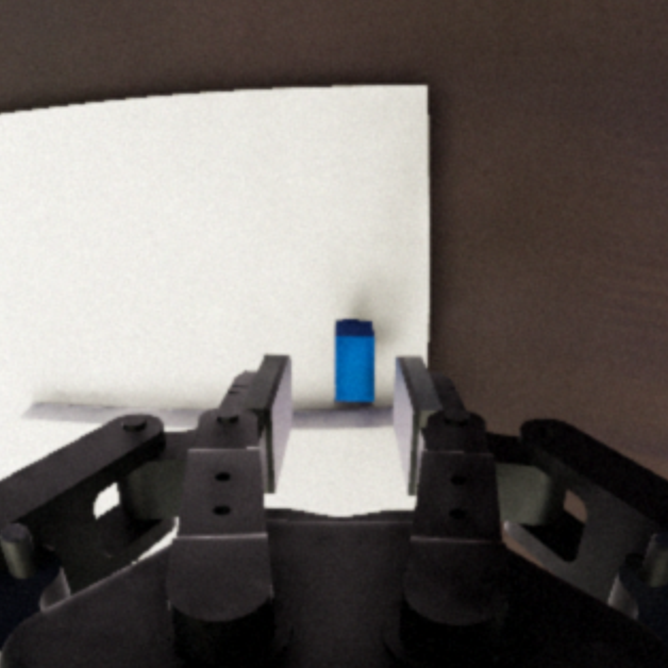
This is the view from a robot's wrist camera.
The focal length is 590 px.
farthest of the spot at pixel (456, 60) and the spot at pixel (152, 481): the spot at pixel (456, 60)
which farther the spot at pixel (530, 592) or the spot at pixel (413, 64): the spot at pixel (413, 64)
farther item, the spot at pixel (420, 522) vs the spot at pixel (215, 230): the spot at pixel (215, 230)
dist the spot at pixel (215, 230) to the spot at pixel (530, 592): 15.3 centimetres
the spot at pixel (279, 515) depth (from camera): 9.0 centimetres
